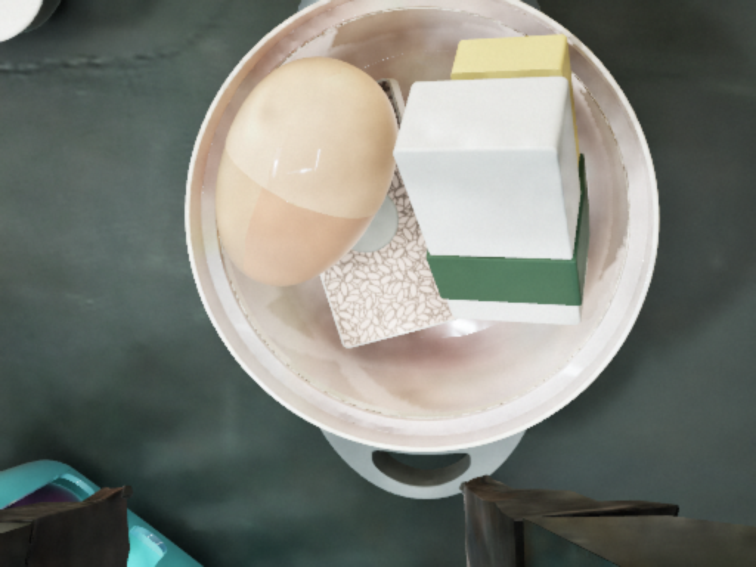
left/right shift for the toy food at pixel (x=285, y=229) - 11 millimeters left
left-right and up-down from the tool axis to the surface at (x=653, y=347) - 95 millimeters right, 22 millimeters down
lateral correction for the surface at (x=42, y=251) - 101 millimeters left
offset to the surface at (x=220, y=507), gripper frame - 43 millimeters left, 87 millimeters down, 158 millimeters forward
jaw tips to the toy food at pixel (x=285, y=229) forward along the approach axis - 90 millimeters
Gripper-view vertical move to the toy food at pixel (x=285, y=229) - Up
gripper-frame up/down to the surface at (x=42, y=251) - 1 millimeter up
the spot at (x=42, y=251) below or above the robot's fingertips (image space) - Above
